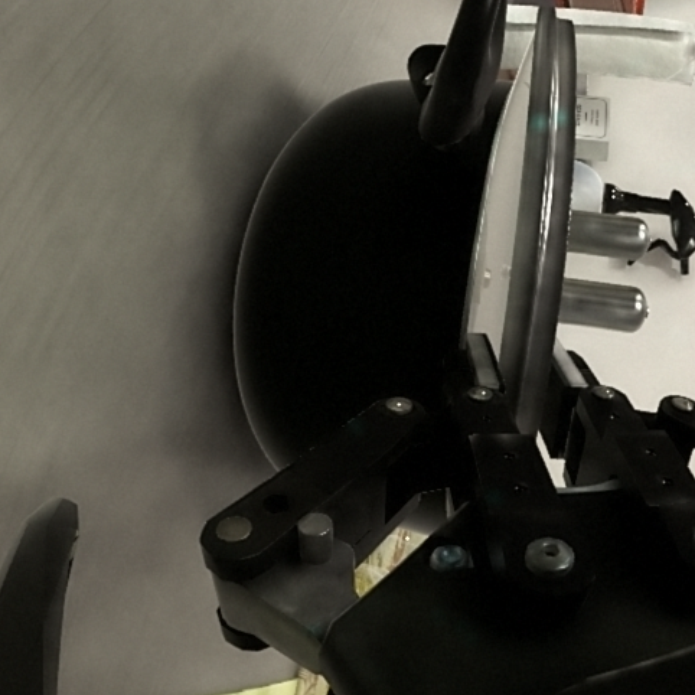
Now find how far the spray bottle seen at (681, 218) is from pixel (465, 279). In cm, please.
62.5

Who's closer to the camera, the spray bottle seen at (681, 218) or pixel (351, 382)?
pixel (351, 382)

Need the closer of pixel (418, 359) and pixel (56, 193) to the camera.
pixel (56, 193)

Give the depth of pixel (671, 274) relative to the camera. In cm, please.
68.0

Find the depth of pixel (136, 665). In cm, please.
20.6

